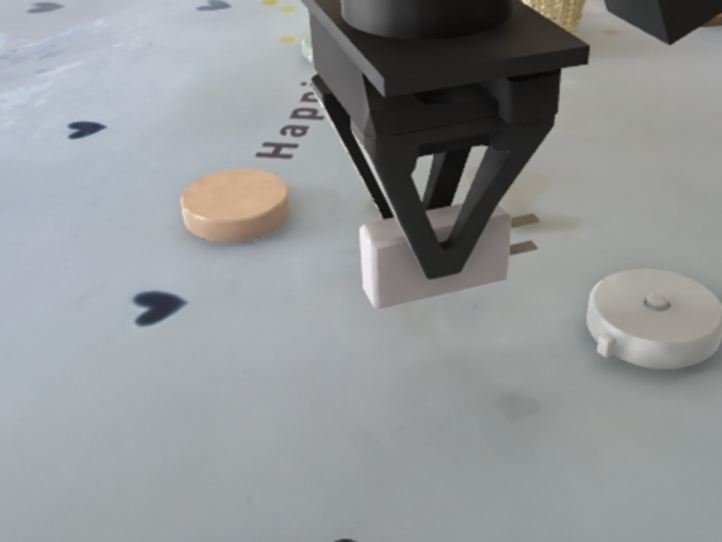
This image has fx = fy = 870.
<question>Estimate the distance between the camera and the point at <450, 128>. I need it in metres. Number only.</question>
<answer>0.280</answer>
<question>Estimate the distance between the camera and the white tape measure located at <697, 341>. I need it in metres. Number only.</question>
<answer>0.350</answer>
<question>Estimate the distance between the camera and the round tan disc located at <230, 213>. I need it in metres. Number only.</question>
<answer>0.451</answer>
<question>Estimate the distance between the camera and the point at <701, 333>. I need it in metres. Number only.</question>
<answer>0.353</answer>
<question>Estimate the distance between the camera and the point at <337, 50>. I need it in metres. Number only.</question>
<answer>0.298</answer>
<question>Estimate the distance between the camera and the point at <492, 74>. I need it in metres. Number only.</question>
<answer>0.253</answer>
